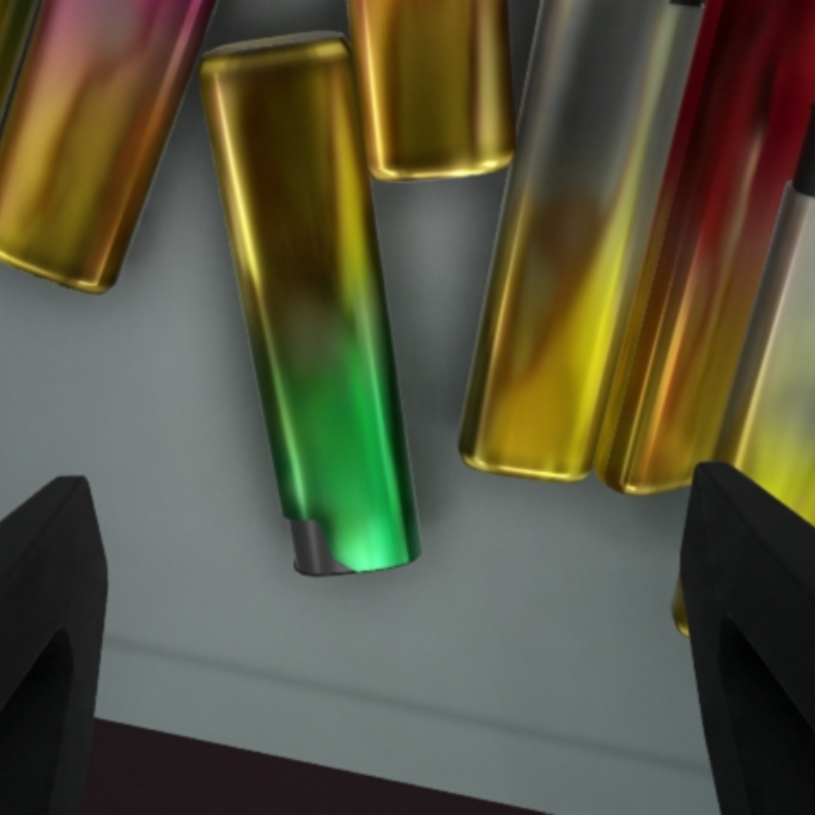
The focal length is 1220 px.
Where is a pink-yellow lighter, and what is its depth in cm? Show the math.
Location: (91, 168)
Opposite edges: (13, 95), (165, 149)
Size in the image = √((165 - 13)² + (149 - 95)²) = 161 px
Actual size ≈ 2.1 cm
Distance from the camera = focal length · actual size / size in the image = 1220 · 2.1 / 161 = 15.9 cm
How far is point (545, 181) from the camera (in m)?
0.16
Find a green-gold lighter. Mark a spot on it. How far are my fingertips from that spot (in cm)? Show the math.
Where the fingertips would meet: at (390, 517), depth ≈ 12.0 cm
Green-gold lighter: at (351, 482), depth ≈ 18.4 cm
Forward = object depth - fingertip depth = 18.4 - 12.0 = 6.4 cm
Right of the fingertips ≈ -0.4 cm
Down from the fingertips ≈ 0.1 cm
Straight-line distance = √(forward² + right² + down²) = √(6.4² + (-0.4)² + 0.1²) = 6.4 cm
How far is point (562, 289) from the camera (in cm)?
17.0
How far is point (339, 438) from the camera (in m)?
0.18
